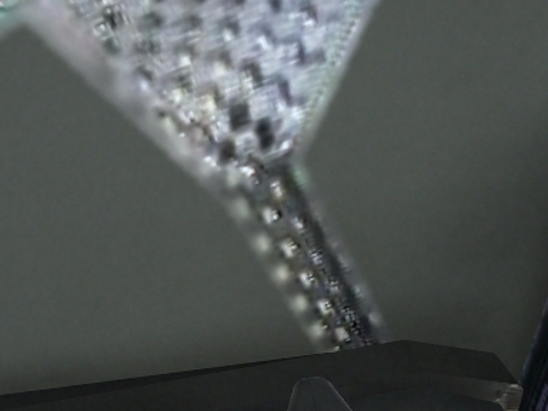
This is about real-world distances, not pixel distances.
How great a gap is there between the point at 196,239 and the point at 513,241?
2.92 inches

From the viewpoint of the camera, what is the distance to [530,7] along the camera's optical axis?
0.427ft

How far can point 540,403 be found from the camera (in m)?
0.169

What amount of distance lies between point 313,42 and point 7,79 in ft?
0.178

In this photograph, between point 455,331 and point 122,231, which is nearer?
point 122,231

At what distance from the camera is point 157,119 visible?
0.123m

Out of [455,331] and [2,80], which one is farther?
[455,331]

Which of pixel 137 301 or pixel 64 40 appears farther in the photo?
pixel 137 301

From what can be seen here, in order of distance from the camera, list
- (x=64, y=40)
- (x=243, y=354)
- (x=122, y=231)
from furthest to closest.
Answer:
(x=243, y=354)
(x=122, y=231)
(x=64, y=40)

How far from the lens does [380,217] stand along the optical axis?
0.146 m

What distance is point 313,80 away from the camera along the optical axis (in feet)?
0.416

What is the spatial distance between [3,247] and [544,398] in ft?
0.427

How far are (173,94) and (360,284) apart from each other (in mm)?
62

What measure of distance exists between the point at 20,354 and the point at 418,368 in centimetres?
8.3

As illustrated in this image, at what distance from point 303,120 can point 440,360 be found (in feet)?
0.195

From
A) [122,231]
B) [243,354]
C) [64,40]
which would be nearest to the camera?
[64,40]

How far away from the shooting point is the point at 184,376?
0.149m

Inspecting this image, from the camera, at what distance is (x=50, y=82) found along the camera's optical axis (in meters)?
0.115

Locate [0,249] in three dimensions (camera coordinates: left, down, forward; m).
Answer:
(0.053, 0.008, 0.128)

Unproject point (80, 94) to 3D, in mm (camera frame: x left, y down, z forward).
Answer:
(34, -20, 117)

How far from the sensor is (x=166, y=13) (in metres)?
0.114

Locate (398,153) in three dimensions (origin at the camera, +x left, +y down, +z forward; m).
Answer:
(-0.026, -0.011, 0.139)

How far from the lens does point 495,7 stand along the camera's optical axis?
0.422ft
